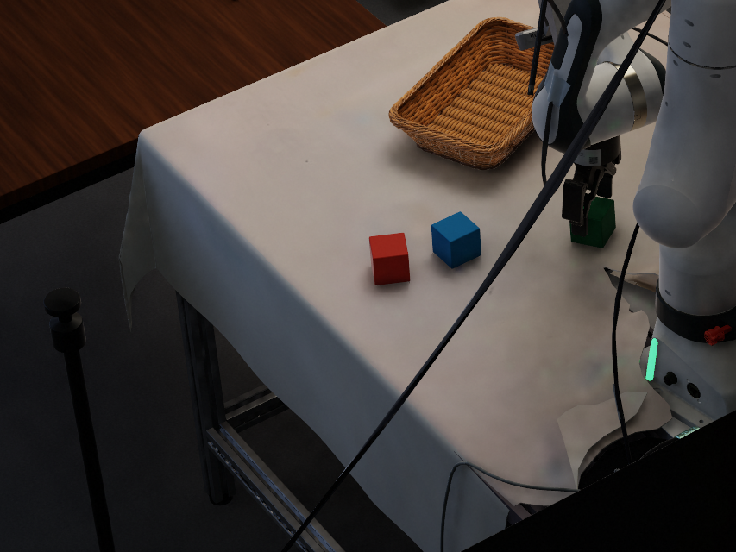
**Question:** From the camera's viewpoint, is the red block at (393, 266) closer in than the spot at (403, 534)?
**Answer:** yes

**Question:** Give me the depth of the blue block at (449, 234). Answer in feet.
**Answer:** It's roughly 12.2 ft from the lens.

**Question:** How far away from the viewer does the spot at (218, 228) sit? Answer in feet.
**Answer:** It's 12.7 ft away.

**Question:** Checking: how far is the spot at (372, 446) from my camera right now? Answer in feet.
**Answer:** Roughly 12.1 ft.

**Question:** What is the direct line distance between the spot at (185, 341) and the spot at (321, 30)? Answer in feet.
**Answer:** About 1.8 ft, straight-line.

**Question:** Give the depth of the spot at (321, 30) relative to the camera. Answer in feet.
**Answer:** The spot at (321, 30) sits about 13.9 ft away.

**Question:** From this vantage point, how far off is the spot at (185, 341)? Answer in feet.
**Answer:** Roughly 13.9 ft from the viewpoint.

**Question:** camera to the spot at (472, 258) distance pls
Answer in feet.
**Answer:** It's roughly 12.3 ft from the lens.

